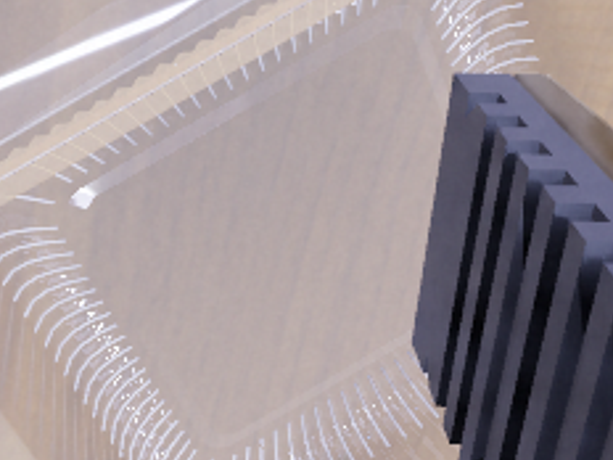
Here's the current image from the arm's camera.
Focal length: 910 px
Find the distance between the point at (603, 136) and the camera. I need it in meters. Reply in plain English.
0.061 m.
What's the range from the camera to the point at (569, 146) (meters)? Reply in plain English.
Depth: 0.059 m.
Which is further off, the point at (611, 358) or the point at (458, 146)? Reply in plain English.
The point at (458, 146), by depth.
